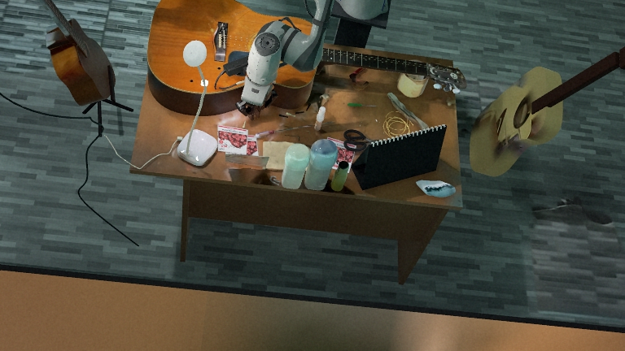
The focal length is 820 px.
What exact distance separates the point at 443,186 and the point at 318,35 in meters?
0.60

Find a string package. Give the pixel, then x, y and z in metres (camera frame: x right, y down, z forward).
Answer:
(250,159), at (-0.175, -0.045, 2.311)

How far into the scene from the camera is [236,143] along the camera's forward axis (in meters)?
2.45

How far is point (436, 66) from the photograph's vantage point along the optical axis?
8.560 ft

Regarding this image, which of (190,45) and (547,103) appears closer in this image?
(190,45)

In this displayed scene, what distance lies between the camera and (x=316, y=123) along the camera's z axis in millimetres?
2499

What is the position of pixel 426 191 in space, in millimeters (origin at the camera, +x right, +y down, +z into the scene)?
(340, 47, 2439)

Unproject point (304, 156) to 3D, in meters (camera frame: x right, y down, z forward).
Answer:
(-0.021, -0.053, 2.259)

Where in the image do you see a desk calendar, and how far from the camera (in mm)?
(398, 166), 2422 mm

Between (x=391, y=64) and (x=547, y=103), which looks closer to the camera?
(x=391, y=64)

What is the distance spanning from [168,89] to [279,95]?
1.104 ft

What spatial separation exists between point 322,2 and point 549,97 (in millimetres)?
1026

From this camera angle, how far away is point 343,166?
2323mm

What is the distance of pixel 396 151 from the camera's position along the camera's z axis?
236.7 centimetres

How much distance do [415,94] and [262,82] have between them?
1.939ft

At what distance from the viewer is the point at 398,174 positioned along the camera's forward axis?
8.030 feet

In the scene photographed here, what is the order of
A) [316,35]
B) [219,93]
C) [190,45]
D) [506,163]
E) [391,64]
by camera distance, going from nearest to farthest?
[190,45], [316,35], [219,93], [391,64], [506,163]

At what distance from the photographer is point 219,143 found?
2438 mm

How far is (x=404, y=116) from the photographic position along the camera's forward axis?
2.60m

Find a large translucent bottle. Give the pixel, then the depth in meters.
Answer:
(322,166), 2.282 meters
